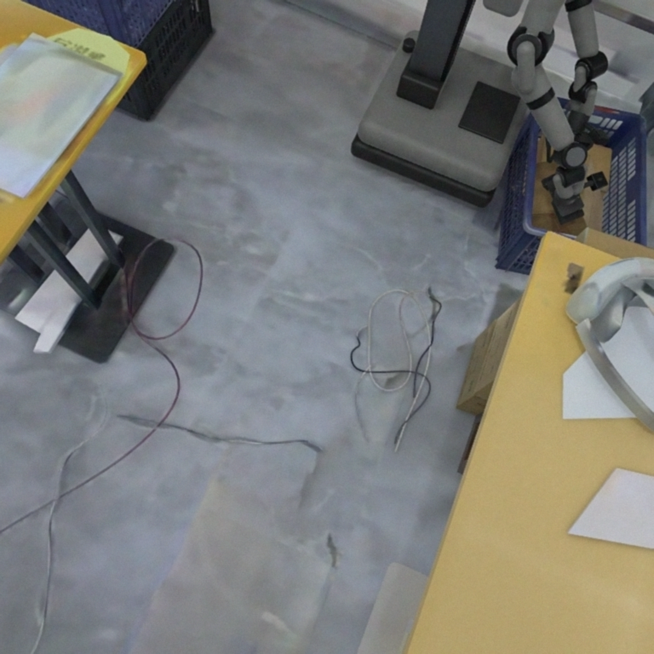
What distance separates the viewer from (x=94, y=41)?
41.54 inches

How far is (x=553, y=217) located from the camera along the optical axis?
5.218 ft

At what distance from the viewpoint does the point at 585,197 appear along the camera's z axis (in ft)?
5.101

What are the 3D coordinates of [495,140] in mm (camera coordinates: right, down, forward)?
(520, -578, 1703)

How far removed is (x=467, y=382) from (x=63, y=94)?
1214mm

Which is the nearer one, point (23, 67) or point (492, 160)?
point (23, 67)

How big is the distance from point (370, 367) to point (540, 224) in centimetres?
66.2

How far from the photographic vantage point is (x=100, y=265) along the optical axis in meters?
1.633

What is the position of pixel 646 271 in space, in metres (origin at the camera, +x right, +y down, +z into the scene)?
(0.511, -0.089, 0.881)

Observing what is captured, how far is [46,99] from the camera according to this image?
0.997 m

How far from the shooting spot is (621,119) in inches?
67.13

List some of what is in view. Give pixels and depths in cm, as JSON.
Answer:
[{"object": "papers", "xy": [36, 115], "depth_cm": 98.4}, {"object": "grey headset", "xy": [630, 277], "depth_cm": 87.4}, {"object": "pale yellow sticker", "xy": [104, 48], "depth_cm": 105.1}, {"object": "white strip", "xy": [62, 310], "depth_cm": 157.8}]

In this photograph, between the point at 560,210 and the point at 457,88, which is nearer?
the point at 560,210

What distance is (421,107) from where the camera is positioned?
1732 mm

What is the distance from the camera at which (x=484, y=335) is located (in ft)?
5.258

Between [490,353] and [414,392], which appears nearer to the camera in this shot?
[490,353]

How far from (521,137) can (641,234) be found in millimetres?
512

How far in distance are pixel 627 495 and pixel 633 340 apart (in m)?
0.257
